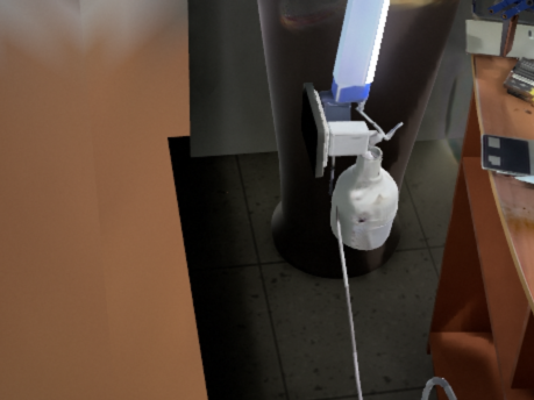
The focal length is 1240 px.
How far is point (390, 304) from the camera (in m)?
2.295
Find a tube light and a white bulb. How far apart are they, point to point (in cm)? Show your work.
Tube light: pixel (354, 42), depth ≈ 128.6 cm
White bulb: pixel (358, 204), depth ≈ 135.0 cm
Difference across the image ≈ 16.8 cm
Depth difference = 135.0 - 128.6 = 6.4 cm
Total distance = sqrt(difference across the image^2 + depth difference^2) = sqrt(16.8^2 + 6.4^2) = 18.0 cm
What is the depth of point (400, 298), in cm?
230.7
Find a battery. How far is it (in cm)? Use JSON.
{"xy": [527, 76], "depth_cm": 155.3}
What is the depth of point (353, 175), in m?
1.352
